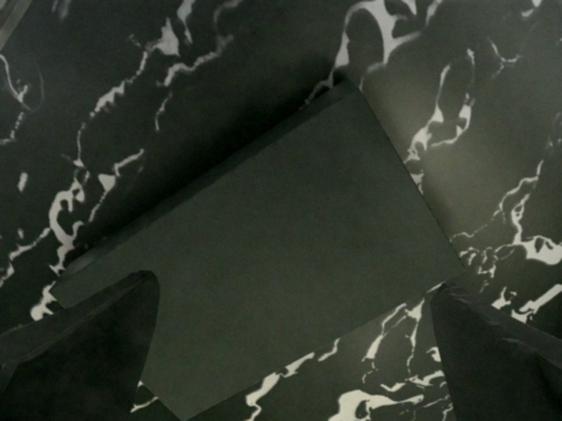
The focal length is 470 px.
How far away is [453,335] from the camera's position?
13.0 centimetres

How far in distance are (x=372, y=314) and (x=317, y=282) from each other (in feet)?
0.10

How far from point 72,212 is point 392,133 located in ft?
0.51

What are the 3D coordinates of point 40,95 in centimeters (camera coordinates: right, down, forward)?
(-10.3, -5.0, 20.1)

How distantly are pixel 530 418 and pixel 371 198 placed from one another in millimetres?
112

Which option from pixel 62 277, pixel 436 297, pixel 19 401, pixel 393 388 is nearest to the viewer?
pixel 19 401

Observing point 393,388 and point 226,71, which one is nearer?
point 226,71

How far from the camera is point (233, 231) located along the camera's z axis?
19.7 cm

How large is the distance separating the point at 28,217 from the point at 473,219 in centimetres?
21.4

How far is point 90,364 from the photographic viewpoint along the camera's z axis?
0.10m

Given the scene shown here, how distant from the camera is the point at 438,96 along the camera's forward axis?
0.20 meters

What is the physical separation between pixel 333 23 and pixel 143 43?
7.8cm

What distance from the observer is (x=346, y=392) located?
27.0 cm

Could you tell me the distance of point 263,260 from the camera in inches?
7.98

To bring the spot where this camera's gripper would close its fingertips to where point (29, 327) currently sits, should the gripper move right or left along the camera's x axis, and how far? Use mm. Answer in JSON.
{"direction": "left", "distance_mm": 57}

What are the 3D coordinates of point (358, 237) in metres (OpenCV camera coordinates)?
(0.033, 0.011, 0.199)

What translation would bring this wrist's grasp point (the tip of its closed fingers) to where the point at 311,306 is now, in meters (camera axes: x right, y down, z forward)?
(0.010, 0.024, 0.071)

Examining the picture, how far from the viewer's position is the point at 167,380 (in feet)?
0.75

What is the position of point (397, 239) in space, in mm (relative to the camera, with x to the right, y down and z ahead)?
(50, 13, 200)

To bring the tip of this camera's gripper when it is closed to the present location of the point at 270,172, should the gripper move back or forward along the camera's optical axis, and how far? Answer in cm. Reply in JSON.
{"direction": "forward", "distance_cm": 4.5}

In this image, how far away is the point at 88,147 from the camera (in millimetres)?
210

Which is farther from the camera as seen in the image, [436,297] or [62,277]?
[62,277]

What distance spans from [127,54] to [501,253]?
19.9cm

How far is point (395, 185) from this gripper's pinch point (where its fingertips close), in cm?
7.1

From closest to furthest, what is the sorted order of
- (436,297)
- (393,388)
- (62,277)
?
1. (436,297)
2. (62,277)
3. (393,388)

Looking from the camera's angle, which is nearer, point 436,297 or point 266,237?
point 436,297

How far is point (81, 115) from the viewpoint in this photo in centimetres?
20.5
